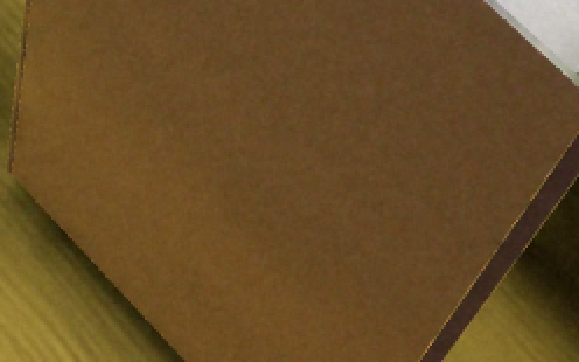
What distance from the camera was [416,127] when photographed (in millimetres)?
332

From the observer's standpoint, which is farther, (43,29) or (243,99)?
(43,29)

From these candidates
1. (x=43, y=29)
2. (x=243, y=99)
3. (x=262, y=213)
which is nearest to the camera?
(x=243, y=99)

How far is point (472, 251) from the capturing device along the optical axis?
343mm

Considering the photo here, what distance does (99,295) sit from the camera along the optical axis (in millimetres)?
523

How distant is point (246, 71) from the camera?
1.220ft

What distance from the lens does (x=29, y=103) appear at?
480 mm

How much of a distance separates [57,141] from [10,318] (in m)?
0.071

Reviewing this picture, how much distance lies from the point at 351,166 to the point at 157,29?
7.0 centimetres

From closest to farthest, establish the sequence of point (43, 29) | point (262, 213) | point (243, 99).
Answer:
point (243, 99) → point (262, 213) → point (43, 29)

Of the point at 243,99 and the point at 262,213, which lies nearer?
the point at 243,99

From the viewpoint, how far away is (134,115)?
1.411 feet

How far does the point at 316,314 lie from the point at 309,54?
0.314ft

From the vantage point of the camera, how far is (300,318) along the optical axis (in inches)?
16.71

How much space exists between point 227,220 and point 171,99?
4.0 cm

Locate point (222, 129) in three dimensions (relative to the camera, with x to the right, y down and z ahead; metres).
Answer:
(-0.018, -0.014, 0.397)

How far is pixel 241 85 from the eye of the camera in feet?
1.237

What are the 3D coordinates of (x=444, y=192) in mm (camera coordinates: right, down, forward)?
(36, 3, 338)

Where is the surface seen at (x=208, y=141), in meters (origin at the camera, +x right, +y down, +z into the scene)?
(-0.022, -0.011, 0.406)

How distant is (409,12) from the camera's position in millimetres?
311

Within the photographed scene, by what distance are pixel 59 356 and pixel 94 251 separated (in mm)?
37

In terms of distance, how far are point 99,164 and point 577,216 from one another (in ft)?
0.687
